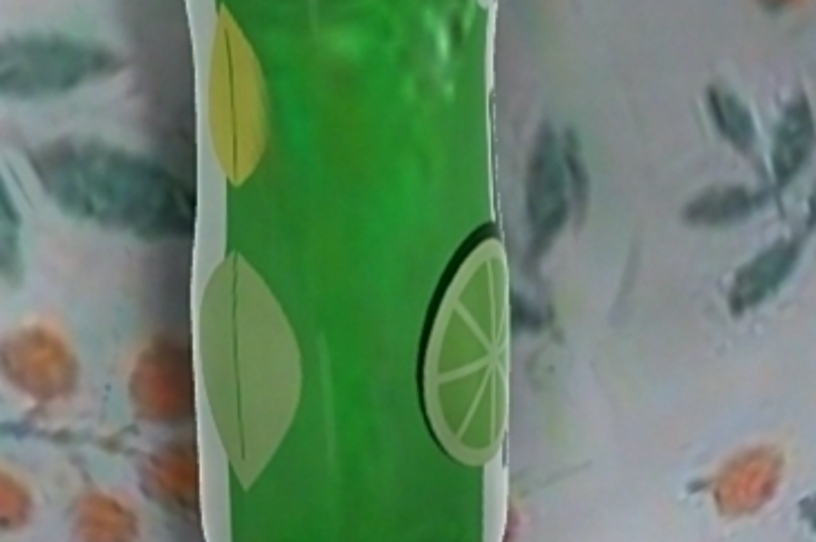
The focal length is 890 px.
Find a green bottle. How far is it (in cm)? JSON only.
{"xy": [348, 83], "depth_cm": 13.2}
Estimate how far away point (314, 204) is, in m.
0.136
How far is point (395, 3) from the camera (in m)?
0.130
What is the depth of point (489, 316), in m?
0.149
